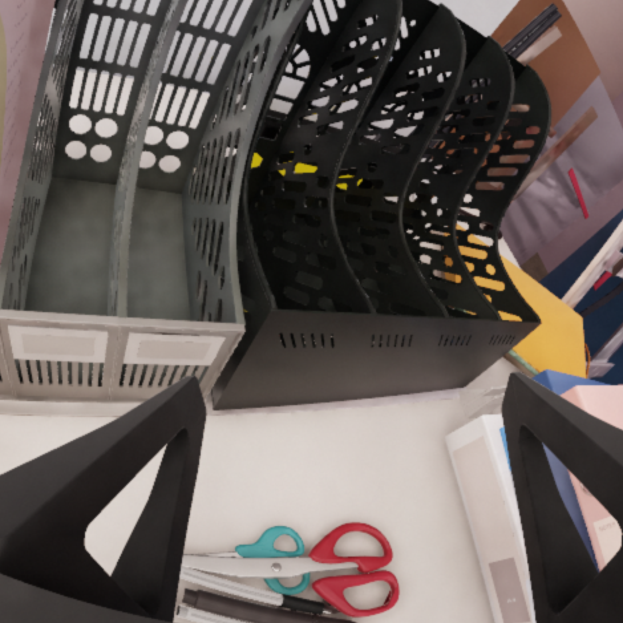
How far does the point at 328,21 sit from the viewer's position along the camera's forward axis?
345 millimetres

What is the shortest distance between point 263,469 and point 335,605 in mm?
125

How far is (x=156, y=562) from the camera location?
0.289 feet

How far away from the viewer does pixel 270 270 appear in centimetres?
44.8

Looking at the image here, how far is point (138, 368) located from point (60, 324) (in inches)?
2.89

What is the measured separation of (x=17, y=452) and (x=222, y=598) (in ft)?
0.585

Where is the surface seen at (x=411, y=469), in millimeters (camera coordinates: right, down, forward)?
(98, 158, 410)

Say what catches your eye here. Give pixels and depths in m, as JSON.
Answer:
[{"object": "black marker", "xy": [213, 607], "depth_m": 0.248}, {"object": "pen", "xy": [247, 593], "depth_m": 0.269}, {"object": "red-handled scissors", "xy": [263, 567], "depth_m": 0.283}, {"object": "grey file organizer", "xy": [104, 255], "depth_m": 0.380}, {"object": "black file organizer", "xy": [396, 319], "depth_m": 0.317}]

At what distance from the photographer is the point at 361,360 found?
14.03 inches

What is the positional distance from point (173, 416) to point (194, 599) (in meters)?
0.231

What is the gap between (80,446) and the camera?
72mm

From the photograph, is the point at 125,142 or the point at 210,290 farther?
the point at 125,142

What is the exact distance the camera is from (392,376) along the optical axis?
406 millimetres

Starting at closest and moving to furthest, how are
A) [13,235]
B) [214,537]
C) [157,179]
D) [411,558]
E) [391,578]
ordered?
[13,235] < [214,537] < [391,578] < [411,558] < [157,179]

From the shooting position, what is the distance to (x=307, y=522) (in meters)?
0.333

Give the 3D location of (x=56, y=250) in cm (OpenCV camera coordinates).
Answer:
(-23.6, -5.6, 35.8)

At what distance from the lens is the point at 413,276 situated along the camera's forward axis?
1.242 ft

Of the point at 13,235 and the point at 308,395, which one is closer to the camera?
the point at 13,235
